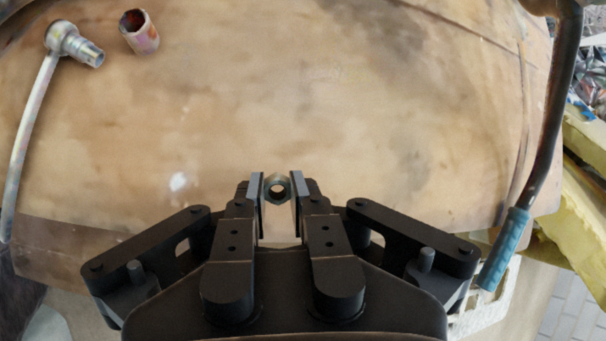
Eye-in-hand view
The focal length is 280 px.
TCP vertical move in camera frame for the silver ratchet wrench: up
left/right shift for the metal socket (millimetres; count left as positive): +101
side shift to align with the silver ratchet wrench (millimetres; positive means left): +155
camera-to-silver ratchet wrench distance (millimetres): 152
